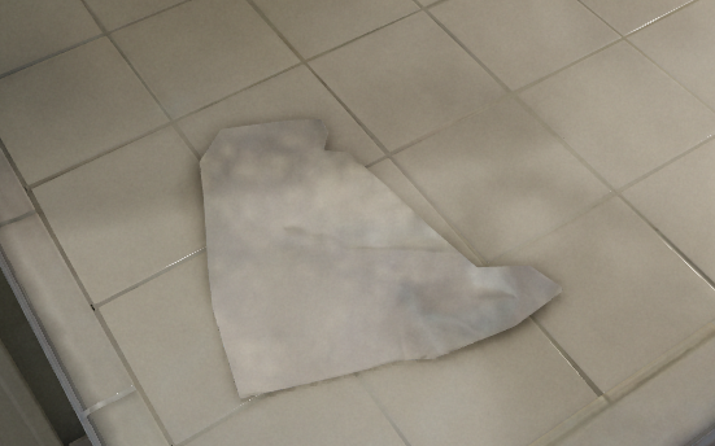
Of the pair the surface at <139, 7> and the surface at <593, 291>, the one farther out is the surface at <139, 7>.
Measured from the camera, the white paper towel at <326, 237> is 60.8 cm away.
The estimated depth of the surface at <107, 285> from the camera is 59.2 cm.
